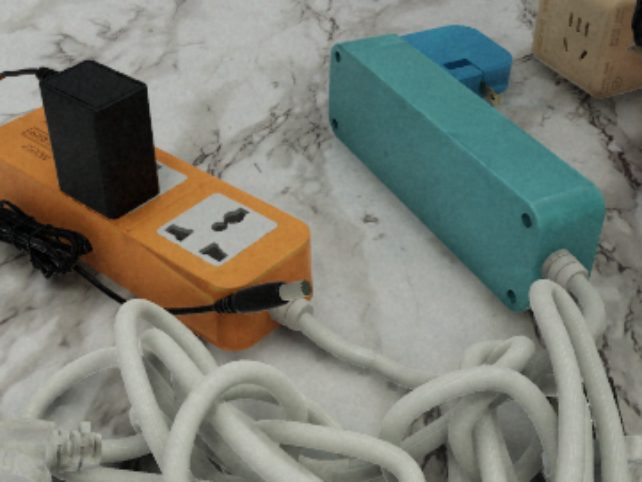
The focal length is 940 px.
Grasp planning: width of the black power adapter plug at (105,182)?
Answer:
~4.1 cm
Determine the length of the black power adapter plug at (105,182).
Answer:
~6.1 cm
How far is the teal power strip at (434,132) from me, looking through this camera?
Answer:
~38.0 cm
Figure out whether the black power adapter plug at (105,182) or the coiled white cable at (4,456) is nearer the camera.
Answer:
The coiled white cable
